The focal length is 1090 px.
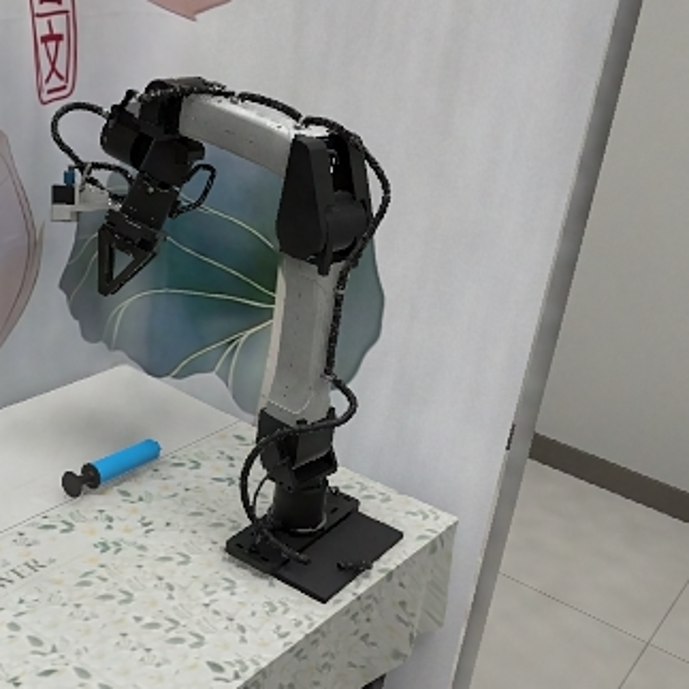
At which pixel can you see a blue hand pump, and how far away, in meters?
(101, 470), 1.312 meters

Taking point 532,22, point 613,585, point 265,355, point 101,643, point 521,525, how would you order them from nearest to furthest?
point 101,643, point 532,22, point 265,355, point 613,585, point 521,525

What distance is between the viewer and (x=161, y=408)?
5.056 feet

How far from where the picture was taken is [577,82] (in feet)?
3.956

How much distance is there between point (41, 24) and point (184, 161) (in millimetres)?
285

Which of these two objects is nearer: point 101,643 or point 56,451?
point 101,643

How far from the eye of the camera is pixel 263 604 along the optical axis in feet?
3.856

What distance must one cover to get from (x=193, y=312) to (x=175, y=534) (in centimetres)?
41.5

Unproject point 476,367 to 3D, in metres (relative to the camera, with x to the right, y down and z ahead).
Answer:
(0.160, 0.029, 1.360)

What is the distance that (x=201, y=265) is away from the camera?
155.0cm

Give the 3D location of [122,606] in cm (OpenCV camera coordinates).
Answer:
(-23.3, 27.6, 112.9)

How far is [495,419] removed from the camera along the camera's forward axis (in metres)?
1.368

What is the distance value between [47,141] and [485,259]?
58.8 cm

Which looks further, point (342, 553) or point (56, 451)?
point (56, 451)

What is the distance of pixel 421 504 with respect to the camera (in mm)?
1420

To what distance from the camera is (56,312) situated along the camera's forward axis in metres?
1.489

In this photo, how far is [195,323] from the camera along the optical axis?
1.584 m

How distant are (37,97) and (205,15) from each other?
25.3 cm
